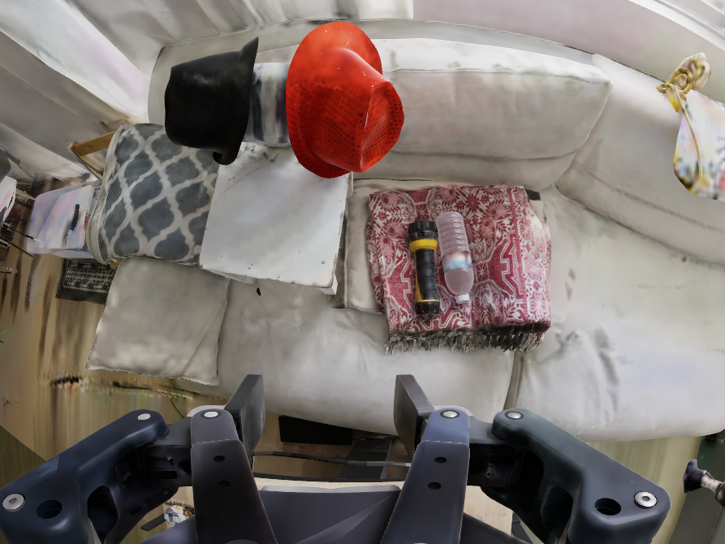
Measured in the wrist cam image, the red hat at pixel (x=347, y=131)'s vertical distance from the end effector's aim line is 22.6 cm up.
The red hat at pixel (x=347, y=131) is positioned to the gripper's right.
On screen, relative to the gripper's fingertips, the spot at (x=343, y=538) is lower.
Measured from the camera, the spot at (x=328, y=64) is 38.9 cm away.
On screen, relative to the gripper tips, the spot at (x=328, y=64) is higher.
